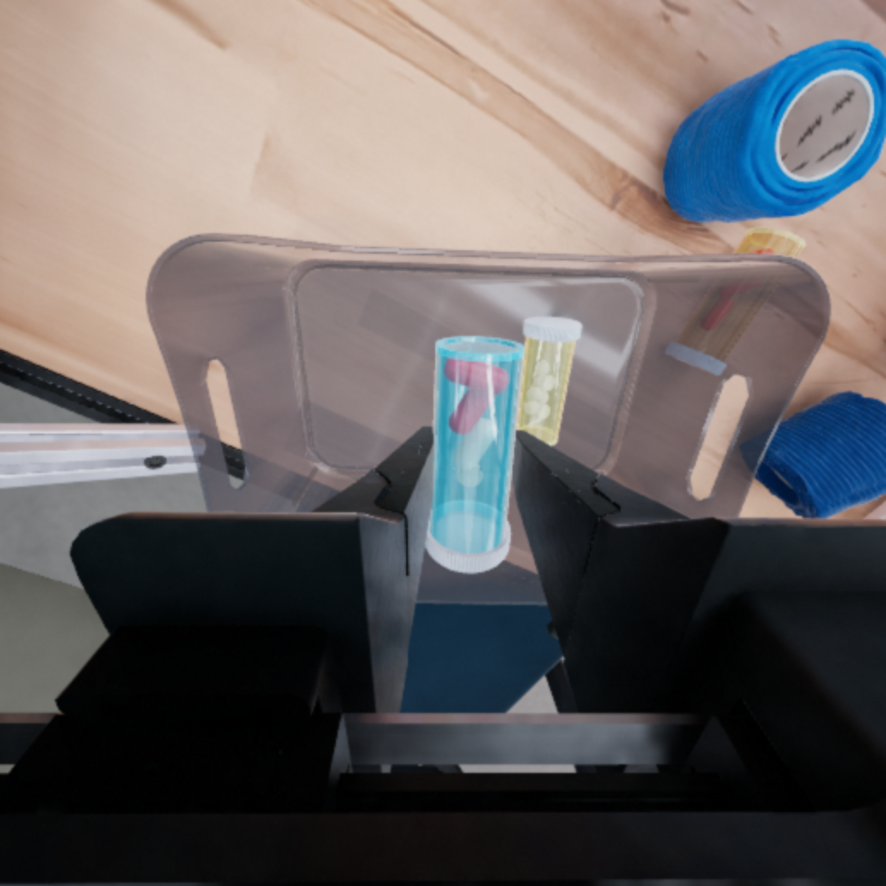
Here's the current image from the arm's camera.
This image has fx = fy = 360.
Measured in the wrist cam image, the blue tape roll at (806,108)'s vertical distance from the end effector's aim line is ten centimetres up.
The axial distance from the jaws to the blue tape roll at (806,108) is six centimetres.
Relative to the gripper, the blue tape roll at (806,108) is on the right.
